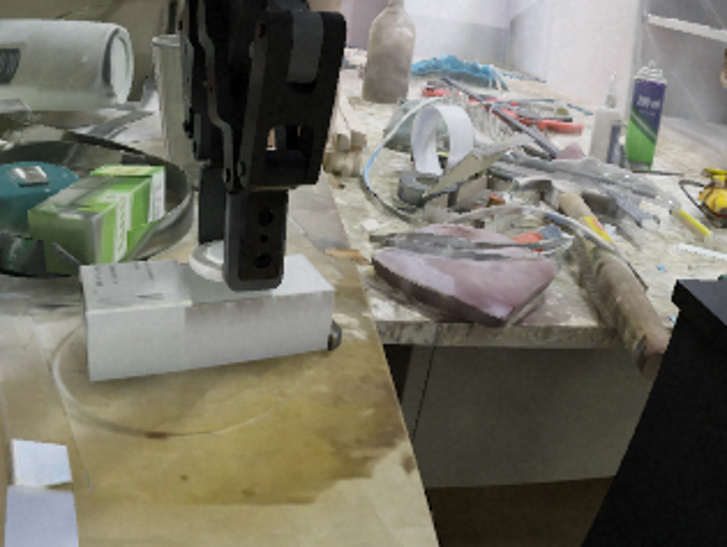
Based on this photo, what's the distance between the grey cylindrical speaker at (95, 72) and the pink cloth at (495, 282) (mm)? Tell me briefly. -> Roughly 387mm.
What depth would a depth sensor at the camera report for the grey cylindrical speaker at (95, 72) (mm)? Answer in a sentence. -> The depth is 557mm.
In three-dimensional space, how far apart are the surface at (548, 458) and the small white carton at (197, 312) (mm)? Tell me briefly. -> Somewhere around 458mm.
Which has the larger distance to the camera, the surface at (649, 236) or the pink cloth at (495, 282)? Answer in a sentence. -> The surface at (649, 236), it's more distant.
How big is the depth gap between the surface at (640, 91) and the surface at (628, 268) (mm)? Tell me briefly. -> Close to 367mm.
The surface at (640, 91) is how far from the surface at (612, 534) (mm)? Tell me briefly. -> Around 766mm.
What distance separates the small white carton at (197, 312) from the camera (mm)? Tell me briefly. -> Around 255mm.
Estimate how far from the lens the surface at (160, 195) is. (Unit: mm) Answer in a sentence. -> The surface at (160, 195) sits about 367mm away.
